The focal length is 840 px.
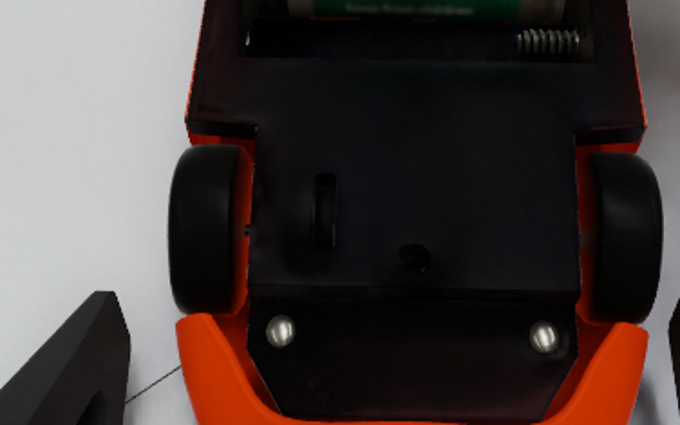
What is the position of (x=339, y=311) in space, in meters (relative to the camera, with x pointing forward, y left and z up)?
(0.125, 0.000, -0.015)

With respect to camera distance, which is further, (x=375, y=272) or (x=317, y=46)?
(x=317, y=46)

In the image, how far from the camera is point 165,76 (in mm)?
178

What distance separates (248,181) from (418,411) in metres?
0.05

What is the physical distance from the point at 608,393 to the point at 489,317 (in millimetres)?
20

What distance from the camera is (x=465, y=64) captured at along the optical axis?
0.13 metres

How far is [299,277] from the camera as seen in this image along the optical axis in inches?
4.80

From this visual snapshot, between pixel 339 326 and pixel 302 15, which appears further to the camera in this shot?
pixel 302 15

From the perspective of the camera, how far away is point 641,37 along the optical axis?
0.582 feet

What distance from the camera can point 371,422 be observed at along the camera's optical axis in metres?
0.12

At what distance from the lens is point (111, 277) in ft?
0.53

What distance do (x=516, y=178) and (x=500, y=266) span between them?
14 millimetres

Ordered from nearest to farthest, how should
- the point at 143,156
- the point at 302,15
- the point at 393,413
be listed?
the point at 393,413, the point at 302,15, the point at 143,156

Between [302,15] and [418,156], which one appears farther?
[302,15]

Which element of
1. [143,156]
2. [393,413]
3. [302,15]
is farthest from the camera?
[143,156]

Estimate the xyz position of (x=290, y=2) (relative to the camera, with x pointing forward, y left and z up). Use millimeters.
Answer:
(148, 9, 37)

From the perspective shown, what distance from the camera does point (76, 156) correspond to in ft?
0.56

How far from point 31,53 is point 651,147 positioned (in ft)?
0.43

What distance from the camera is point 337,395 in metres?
0.12

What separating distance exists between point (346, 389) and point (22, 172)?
0.09 metres

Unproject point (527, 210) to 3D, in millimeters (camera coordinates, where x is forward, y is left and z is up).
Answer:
(124, -28, 0)

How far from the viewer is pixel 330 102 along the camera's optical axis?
0.13 meters

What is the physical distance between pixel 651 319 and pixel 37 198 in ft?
0.40
